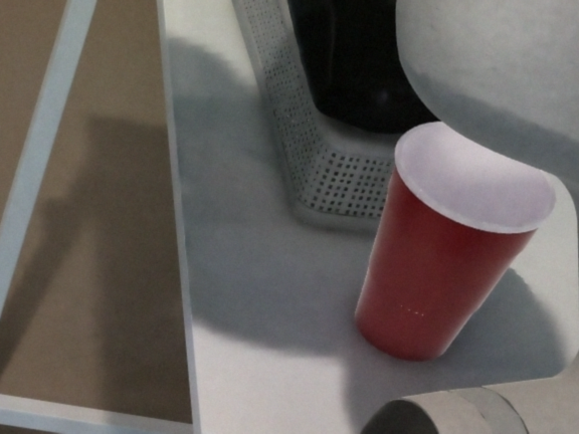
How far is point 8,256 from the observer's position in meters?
2.479

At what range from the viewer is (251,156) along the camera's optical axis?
1789mm

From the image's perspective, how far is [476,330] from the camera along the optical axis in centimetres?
171.8

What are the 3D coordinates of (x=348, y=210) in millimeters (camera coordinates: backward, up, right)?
(-1774, 4, 36)

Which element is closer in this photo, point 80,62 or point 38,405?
point 38,405

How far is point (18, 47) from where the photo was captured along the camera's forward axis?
10.345 feet

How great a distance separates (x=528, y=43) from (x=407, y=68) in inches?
2.69

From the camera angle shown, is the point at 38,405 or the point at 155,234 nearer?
the point at 38,405

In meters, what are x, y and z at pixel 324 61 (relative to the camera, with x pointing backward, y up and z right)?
(-1.740, 0.093, 0.021)

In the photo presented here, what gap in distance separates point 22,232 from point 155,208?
544 mm

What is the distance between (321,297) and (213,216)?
8.5 centimetres

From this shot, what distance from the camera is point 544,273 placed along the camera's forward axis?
1782 millimetres

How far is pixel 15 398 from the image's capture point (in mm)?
2604

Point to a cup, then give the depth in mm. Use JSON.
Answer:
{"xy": [402, 303], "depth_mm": 1645}

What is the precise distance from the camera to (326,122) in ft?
5.673

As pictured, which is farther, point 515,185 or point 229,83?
point 229,83

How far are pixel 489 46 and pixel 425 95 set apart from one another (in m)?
0.051

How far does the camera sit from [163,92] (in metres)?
3.166
